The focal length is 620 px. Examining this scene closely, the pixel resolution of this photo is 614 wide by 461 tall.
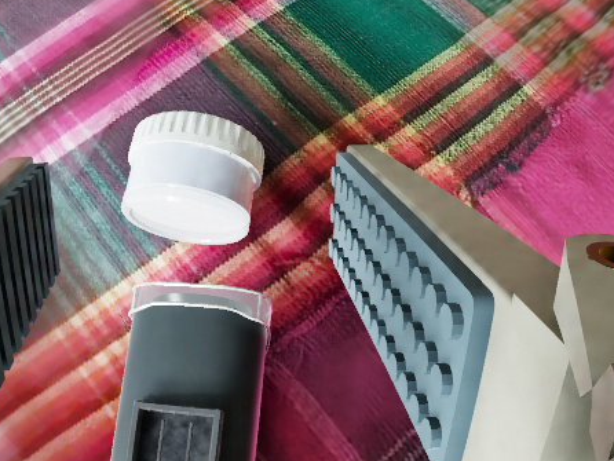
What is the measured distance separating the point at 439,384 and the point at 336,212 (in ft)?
0.152

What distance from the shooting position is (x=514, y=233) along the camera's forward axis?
0.141 metres

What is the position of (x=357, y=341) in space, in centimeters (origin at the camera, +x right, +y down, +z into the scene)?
(1.1, 2.4, 13.0)

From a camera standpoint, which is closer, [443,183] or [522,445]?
[522,445]

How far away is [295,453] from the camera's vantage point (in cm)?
12.1

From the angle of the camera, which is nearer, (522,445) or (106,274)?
(522,445)

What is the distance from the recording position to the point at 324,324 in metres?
0.131

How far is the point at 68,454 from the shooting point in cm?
11.9

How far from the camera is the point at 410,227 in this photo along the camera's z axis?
2.53 inches

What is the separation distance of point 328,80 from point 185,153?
0.055m

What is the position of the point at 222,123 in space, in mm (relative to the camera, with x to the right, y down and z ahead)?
(-16, -21, 119)

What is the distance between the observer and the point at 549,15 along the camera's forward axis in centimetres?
16.7

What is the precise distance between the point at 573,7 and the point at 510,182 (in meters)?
0.068

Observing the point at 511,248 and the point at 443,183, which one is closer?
the point at 511,248

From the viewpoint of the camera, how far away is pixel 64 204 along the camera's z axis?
0.462 ft

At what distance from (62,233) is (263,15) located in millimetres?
80

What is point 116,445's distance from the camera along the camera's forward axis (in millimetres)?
102
